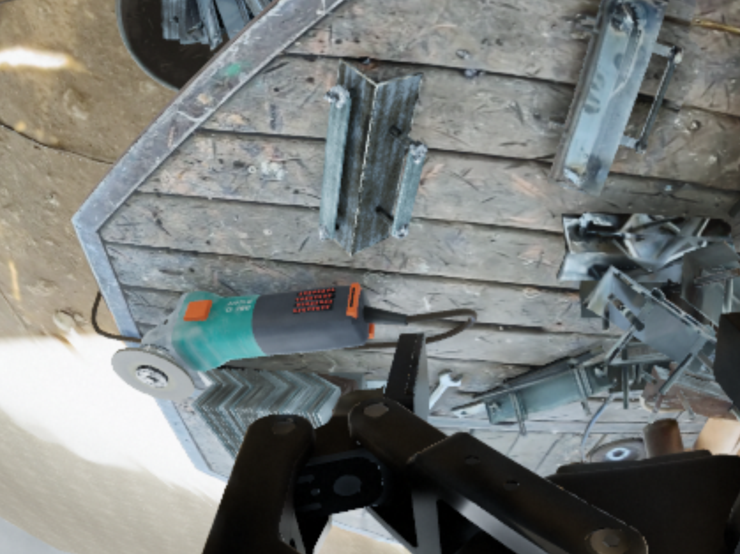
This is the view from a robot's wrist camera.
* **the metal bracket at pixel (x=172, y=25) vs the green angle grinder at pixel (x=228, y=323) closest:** the green angle grinder
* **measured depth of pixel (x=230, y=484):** 0.09 meters
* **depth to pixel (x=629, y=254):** 0.47 meters
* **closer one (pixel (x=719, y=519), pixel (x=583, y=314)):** pixel (x=719, y=519)
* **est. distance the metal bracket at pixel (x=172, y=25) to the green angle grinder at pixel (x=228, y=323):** 0.64 meters
